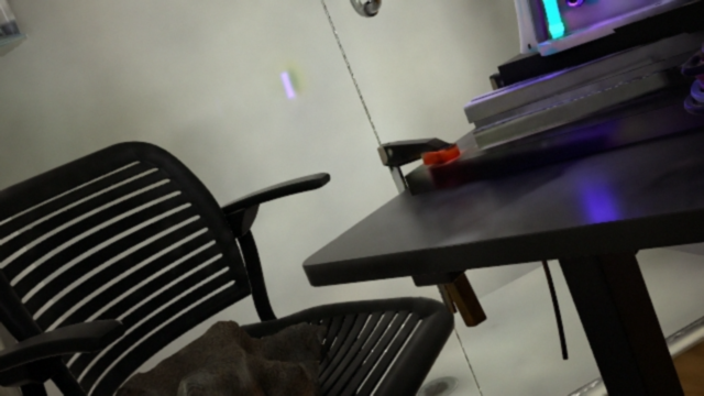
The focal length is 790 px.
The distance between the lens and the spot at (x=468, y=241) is 536 mm.
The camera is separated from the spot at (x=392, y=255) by 582 mm.
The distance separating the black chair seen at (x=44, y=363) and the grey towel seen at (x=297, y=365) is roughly 311 mm.
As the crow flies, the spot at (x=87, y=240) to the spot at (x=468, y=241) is 817 mm.
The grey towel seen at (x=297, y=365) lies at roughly 1035 mm from the camera.
